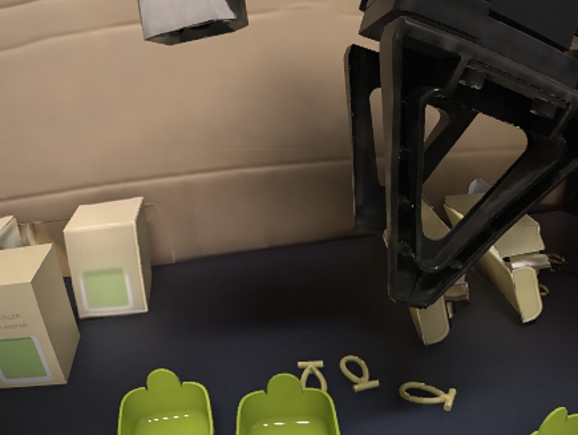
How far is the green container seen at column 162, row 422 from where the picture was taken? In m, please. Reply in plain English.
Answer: That's 0.195 meters.
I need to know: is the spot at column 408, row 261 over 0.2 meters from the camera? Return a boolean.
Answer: False
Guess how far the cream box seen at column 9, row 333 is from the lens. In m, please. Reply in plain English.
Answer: The depth is 0.205 meters.
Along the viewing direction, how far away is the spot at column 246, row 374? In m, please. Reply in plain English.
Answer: 0.233 meters or so.
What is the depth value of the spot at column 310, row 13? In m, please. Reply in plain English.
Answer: Roughly 0.320 meters from the viewpoint.
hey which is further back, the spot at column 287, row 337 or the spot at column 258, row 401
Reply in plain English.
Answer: The spot at column 287, row 337 is more distant.
